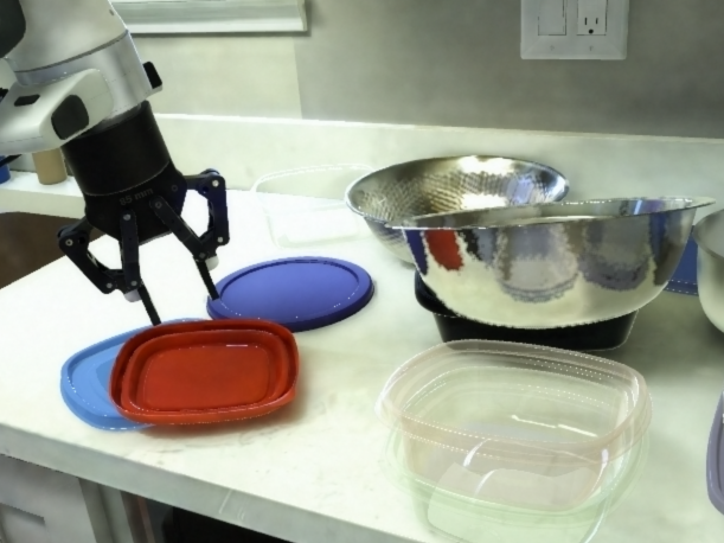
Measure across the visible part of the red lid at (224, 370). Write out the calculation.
Physical size ≈ 17.2 cm
Edge pixels: (110, 377), (298, 366)
Size in the image = √((298 − 110)² + (377 − 366)²) = 188 px
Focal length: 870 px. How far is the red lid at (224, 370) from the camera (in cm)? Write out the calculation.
Distance = focal length × physical size / size in the image = 870 × 17.2 / 188 = 79.6 cm
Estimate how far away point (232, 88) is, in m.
1.305
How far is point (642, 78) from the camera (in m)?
1.026
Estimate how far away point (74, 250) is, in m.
0.682
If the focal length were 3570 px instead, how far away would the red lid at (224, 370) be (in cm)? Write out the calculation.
Distance = focal length × physical size / size in the image = 3570 × 17.2 / 188 = 326.6 cm
